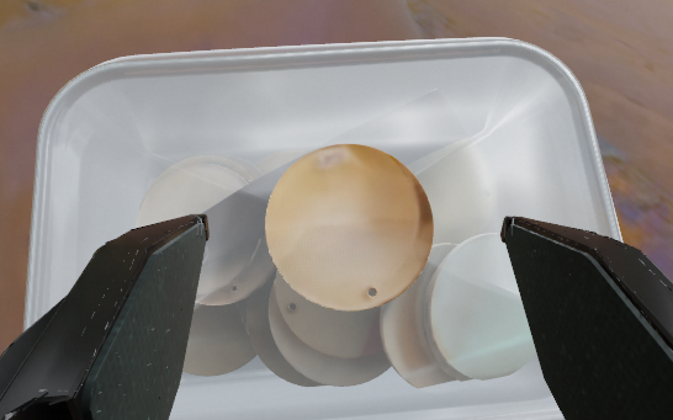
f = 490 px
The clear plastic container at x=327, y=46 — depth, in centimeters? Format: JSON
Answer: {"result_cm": 16.0}
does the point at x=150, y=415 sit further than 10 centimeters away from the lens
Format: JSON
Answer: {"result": false}
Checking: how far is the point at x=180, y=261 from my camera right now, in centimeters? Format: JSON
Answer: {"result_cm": 8.2}
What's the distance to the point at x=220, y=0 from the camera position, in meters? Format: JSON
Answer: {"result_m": 0.219}
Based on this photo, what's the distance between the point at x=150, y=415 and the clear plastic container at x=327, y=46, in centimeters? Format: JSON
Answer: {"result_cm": 12.5}
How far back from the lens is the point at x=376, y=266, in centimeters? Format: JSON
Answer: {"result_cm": 14.0}
